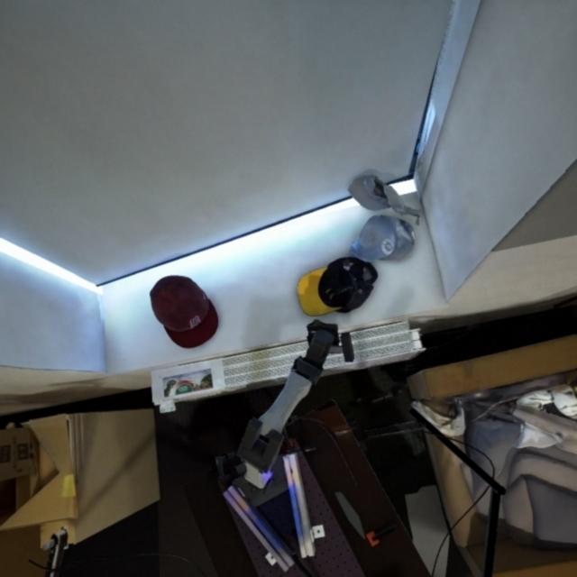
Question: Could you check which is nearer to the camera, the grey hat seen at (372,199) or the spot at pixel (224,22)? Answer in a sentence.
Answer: The spot at pixel (224,22) is closer.

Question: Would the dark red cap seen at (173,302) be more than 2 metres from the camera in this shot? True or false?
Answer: False

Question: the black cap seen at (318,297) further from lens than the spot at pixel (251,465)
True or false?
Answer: True

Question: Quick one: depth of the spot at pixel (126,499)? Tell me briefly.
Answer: 1.89 metres, roughly.

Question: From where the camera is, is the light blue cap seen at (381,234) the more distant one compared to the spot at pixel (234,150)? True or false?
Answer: True

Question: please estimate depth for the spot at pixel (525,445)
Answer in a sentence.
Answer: The depth is 1.45 metres.

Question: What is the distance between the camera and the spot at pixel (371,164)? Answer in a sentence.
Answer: That's 1.36 metres.

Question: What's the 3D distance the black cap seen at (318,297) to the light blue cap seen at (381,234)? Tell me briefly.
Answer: Close to 0.31 metres.

